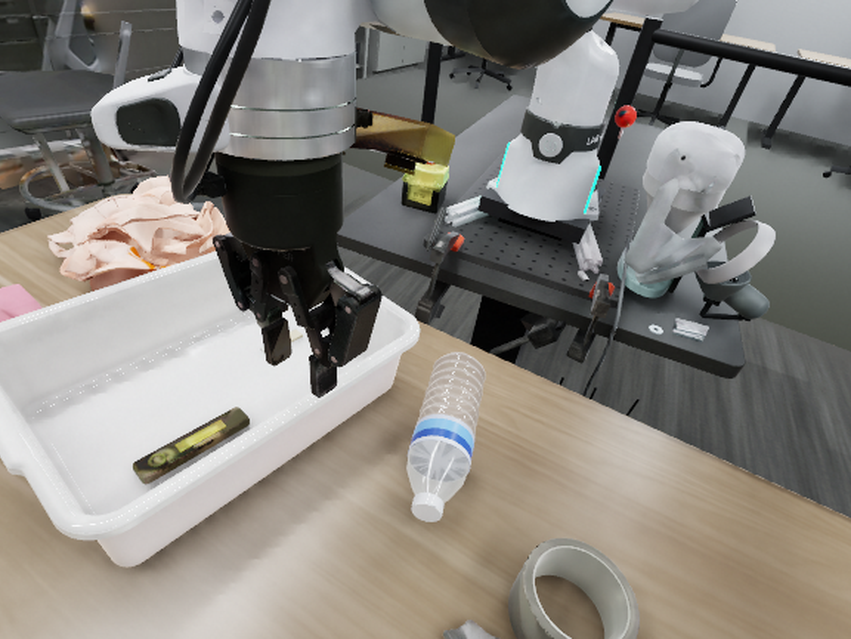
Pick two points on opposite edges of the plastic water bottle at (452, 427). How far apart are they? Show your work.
Physical span ~ 5.9 cm
Edge pixels: (418, 418), (475, 433)
Span in the image = sqrt((475 - 418)**2 + (433 - 418)**2) = 59 px
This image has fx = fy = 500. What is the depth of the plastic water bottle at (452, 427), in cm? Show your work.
Distance = focal length * physical span / span in the image = 500 * 5.9 / 59 = 50.0 cm
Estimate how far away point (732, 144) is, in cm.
61.9
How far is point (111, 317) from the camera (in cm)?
52.9
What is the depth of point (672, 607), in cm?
43.6
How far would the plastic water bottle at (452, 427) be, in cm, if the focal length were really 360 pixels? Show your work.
Distance = focal length * physical span / span in the image = 360 * 5.9 / 59 = 36.0 cm
